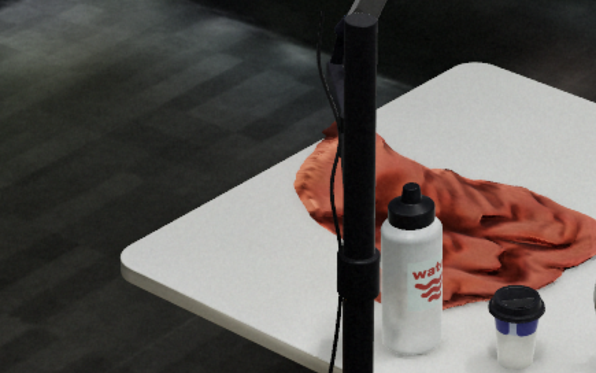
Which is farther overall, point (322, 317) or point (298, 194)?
point (298, 194)

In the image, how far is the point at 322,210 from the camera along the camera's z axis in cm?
408.1

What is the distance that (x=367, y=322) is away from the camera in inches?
111.92

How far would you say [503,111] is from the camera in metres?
4.39

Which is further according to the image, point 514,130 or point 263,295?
point 514,130

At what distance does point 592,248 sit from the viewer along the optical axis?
3978 mm

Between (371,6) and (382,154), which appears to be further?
(382,154)

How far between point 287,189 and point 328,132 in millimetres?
191

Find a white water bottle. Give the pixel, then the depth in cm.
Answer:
(417, 259), 365.8 cm

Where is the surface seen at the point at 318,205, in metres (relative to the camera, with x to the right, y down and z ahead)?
(0.033, 0.029, 4.091)

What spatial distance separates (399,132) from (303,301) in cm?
55.7

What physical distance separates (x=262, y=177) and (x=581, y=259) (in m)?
0.57

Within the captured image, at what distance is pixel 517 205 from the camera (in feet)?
13.42

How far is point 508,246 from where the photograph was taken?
3980 mm

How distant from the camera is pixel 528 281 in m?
3.90

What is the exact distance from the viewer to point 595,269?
394.1cm

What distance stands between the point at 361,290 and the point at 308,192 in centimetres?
132.2

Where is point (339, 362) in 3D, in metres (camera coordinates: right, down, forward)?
(0.059, 0.254, 3.721)

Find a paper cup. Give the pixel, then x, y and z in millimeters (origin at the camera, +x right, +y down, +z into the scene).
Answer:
(510, 343), at (303, 224, 3675)
